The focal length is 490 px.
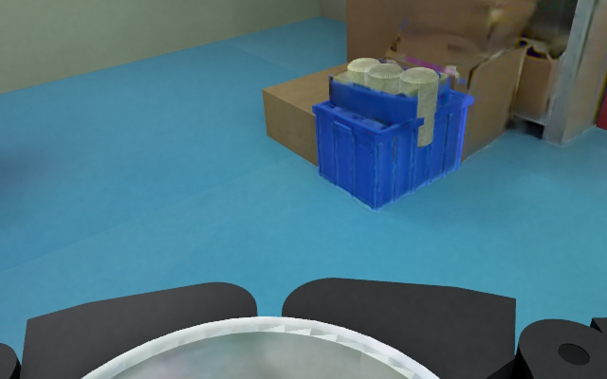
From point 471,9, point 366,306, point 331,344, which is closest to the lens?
point 331,344

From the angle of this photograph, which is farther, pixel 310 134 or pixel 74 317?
pixel 310 134

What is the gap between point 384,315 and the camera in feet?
0.382

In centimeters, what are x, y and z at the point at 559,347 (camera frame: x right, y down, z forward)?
(5.4, 3.4, 10.3)

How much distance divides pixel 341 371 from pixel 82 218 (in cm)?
193.6

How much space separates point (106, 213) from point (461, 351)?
1.914 metres

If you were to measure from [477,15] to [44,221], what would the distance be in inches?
72.17

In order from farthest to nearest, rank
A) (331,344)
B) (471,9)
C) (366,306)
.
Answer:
(471,9) → (366,306) → (331,344)

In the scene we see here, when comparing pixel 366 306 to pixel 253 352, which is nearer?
pixel 253 352

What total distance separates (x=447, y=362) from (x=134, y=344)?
70 mm

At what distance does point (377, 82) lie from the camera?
1.709 metres

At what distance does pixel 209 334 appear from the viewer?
0.091 meters

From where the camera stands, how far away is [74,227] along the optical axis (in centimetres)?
178.4

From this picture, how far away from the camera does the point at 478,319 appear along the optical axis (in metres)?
0.113

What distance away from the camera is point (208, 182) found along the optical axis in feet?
6.552

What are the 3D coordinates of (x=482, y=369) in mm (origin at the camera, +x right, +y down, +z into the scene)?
(37, 37, 101)

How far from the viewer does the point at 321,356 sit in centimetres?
9.2

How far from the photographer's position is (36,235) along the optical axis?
175.9cm

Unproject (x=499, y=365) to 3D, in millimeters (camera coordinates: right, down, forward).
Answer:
(41, 37, 101)

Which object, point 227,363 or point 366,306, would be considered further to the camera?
point 366,306

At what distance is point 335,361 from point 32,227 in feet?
6.524

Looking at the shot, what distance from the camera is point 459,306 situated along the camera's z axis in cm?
11.8
